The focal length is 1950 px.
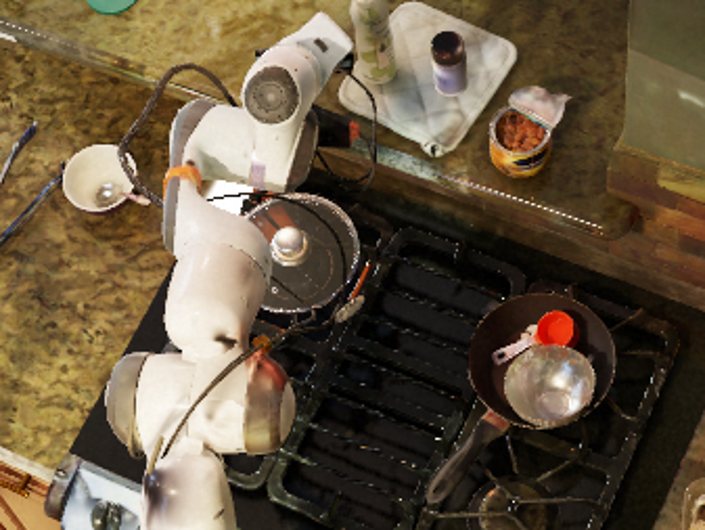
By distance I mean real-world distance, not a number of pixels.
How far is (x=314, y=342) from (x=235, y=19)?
497 mm

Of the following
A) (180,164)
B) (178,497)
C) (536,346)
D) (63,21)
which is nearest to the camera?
(178,497)

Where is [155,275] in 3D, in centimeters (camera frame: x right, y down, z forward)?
(-29.3, 1.6, 289.9)

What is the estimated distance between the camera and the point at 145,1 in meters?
2.918

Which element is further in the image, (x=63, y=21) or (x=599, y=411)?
(x=63, y=21)

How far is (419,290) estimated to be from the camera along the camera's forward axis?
9.310 ft

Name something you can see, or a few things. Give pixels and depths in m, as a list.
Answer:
- white spray can (369, 57): 2.734 m
- grate (463, 407): 2.705 m

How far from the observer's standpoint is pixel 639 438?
2.675 meters

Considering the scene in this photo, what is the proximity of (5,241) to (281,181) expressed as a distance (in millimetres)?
659

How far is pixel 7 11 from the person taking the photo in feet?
9.632

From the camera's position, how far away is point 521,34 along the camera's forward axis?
2.821 meters

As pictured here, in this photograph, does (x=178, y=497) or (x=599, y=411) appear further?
(x=599, y=411)

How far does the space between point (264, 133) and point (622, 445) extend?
2.287 feet

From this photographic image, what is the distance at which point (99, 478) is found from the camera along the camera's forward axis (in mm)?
2755

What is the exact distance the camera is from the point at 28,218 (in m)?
2.950

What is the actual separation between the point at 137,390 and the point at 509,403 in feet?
2.188

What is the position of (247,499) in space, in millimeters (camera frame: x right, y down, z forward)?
(-146, 328, 2721)

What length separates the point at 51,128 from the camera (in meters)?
3.036
